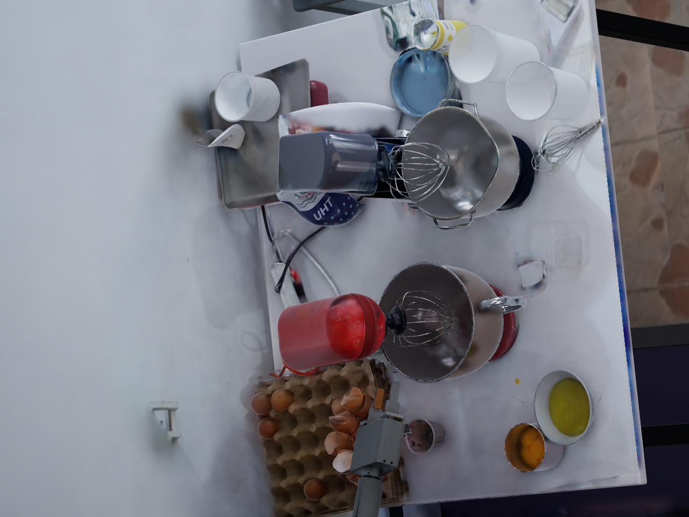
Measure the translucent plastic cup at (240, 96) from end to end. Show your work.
Real size ≈ 13.2 cm
Edges: (214, 96), (279, 96)
Size in the image = 279 - 214 = 65 px
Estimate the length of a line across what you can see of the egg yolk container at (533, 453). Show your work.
Real size ≈ 10.4 cm
Edges: (509, 431), (550, 468)
Size in the image = √((550 - 509)² + (468 - 431)²) = 55 px
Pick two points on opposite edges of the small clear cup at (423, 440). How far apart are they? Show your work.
Real size ≈ 6.9 cm
Edges: (419, 455), (430, 421)
Size in the image = √((430 - 419)² + (455 - 421)²) = 36 px
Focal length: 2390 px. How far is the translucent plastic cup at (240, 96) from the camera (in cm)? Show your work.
Depth = focal length · real size / size in the image = 2390 · 13.2 / 65 = 485.4 cm
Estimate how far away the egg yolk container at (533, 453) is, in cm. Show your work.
Depth = focal length · real size / size in the image = 2390 · 10.4 / 55 = 451.9 cm
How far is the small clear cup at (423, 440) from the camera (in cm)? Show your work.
Depth = focal length · real size / size in the image = 2390 · 6.9 / 36 = 458.1 cm
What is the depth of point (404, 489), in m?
4.72
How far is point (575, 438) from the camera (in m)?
4.46
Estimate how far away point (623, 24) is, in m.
4.74
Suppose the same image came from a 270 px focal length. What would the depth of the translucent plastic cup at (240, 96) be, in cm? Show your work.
Depth = focal length · real size / size in the image = 270 · 13.2 / 65 = 54.8 cm
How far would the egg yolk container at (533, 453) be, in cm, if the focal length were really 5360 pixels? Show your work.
Depth = focal length · real size / size in the image = 5360 · 10.4 / 55 = 1013.5 cm
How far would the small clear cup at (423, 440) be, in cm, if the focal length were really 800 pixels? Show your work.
Depth = focal length · real size / size in the image = 800 · 6.9 / 36 = 153.3 cm
